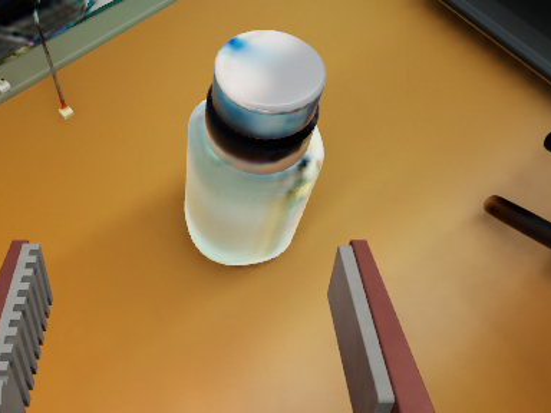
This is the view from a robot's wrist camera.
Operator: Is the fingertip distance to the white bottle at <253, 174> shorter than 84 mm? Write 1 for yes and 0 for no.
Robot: 0
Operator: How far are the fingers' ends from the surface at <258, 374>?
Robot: Around 163 mm
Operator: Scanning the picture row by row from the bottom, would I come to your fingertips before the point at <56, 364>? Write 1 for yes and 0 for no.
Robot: 0
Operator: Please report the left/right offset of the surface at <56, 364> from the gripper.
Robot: Left by 64 mm
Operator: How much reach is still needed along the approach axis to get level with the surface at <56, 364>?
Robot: Around 67 mm
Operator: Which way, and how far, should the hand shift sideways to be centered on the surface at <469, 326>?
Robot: Right by 143 mm
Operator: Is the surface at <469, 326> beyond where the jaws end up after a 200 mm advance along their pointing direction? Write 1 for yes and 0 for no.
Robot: 0
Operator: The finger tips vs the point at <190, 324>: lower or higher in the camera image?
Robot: Higher
